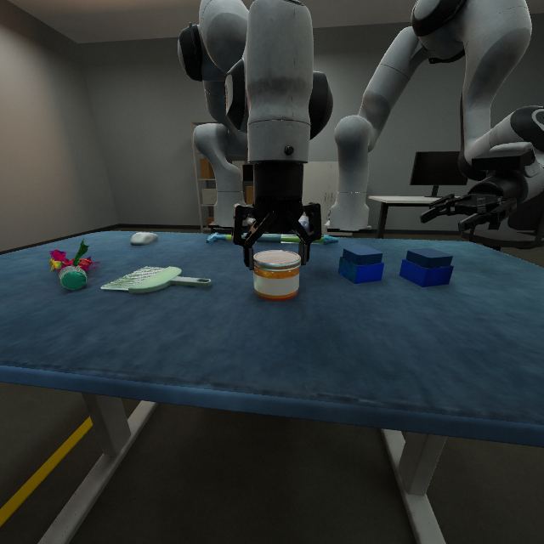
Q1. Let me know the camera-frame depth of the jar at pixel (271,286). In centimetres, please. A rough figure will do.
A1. 39 cm

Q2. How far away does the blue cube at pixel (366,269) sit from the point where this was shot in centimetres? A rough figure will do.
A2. 46 cm

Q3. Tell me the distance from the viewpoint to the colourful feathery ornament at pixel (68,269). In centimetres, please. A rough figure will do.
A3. 44 cm

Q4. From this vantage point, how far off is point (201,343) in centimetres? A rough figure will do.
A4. 30 cm

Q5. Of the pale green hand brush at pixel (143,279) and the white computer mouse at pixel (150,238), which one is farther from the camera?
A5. the white computer mouse

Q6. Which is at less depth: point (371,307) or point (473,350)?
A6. point (473,350)

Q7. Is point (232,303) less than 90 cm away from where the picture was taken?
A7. yes

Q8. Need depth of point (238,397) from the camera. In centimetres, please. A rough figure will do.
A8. 23 cm

